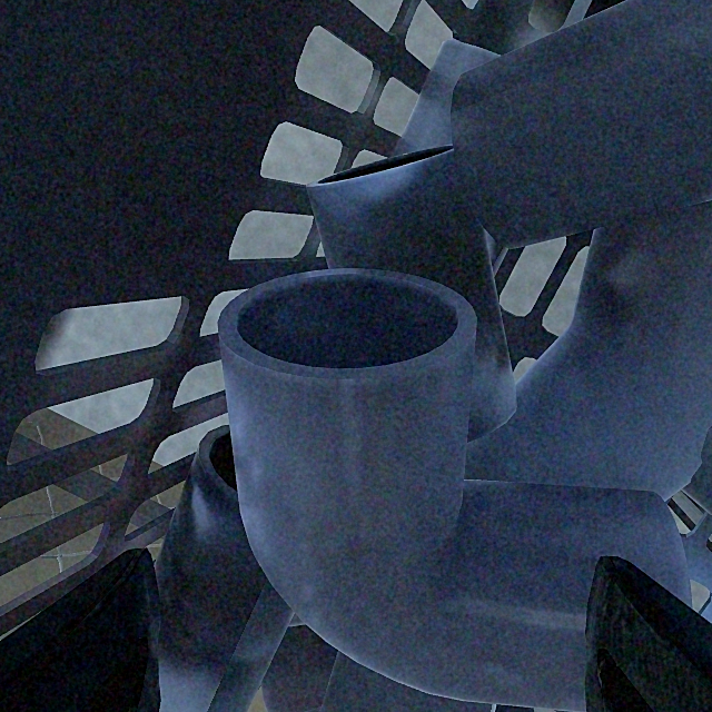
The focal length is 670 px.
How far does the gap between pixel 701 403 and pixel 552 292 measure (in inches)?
2.85

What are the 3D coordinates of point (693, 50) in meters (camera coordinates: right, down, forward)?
(0.056, -0.051, 0.111)

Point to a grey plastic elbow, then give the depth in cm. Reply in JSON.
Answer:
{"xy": [405, 606], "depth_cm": 12.7}

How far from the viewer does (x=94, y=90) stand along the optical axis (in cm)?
9.0

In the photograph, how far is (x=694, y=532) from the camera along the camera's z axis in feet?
0.693

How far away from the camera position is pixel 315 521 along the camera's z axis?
0.116 meters

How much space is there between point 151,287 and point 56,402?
2.6 cm

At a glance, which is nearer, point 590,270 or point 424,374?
point 424,374

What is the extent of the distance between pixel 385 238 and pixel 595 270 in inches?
2.28

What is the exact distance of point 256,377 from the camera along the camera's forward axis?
107mm

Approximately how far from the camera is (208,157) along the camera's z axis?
11.8 cm

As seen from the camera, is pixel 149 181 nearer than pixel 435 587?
Yes

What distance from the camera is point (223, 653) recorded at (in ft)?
0.568

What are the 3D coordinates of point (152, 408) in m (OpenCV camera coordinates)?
(-0.044, 0.011, 0.145)

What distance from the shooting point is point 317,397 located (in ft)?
0.341

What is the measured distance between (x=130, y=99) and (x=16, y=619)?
0.108 meters

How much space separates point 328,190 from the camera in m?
0.142

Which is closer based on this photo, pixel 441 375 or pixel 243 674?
pixel 441 375
